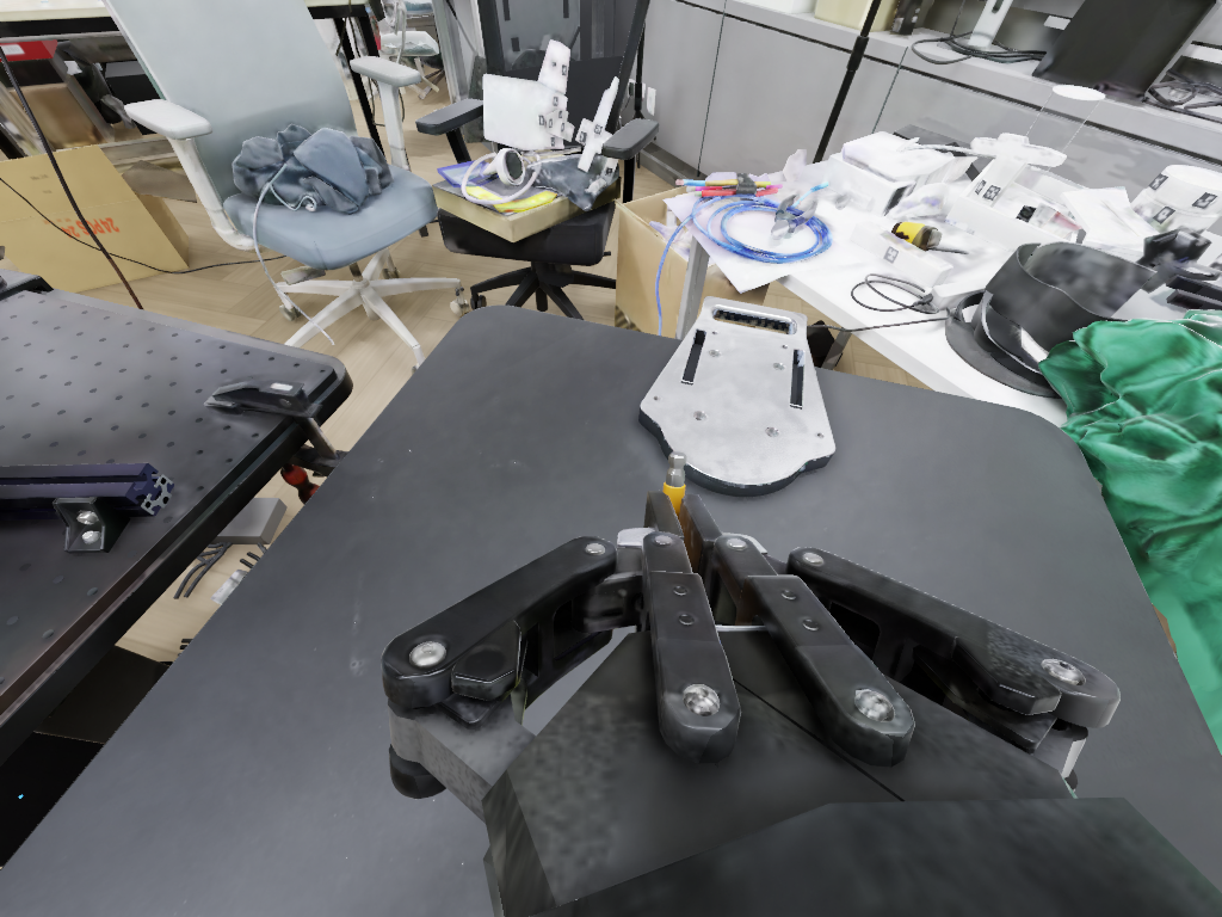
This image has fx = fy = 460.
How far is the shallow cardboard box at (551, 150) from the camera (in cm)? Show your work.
Real size ≈ 43.1 cm
Edges: (483, 116), (620, 185)
Apparent size = √((620 − 483)² + (185 − 116)²) = 153 px
Depth = focal length × real size / apparent size = 460 × 43.1 / 153 = 129.6 cm
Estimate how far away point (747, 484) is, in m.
0.40
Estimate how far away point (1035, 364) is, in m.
0.58
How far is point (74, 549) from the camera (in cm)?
33.0
